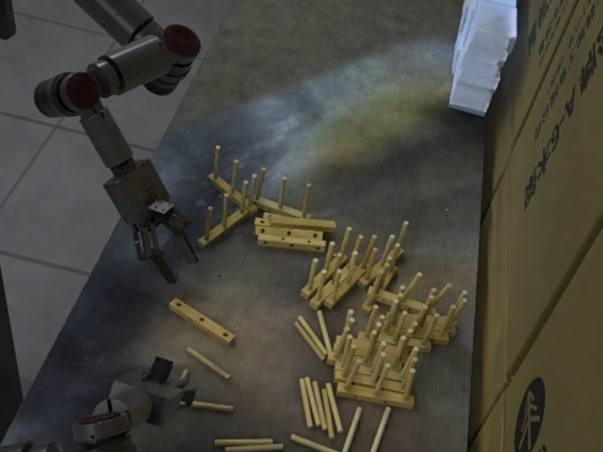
Roughly how far is the pale wooden holed bar at 181,309 from the point at 591,208 in the actual scene? -> Roughly 0.73 m
What's the camera's distance to the pale wooden holed bar at 181,309? -> Roughly 1.48 m
How far away from the viewer does the point at 141,387 sit? -> Roughly 1.12 m
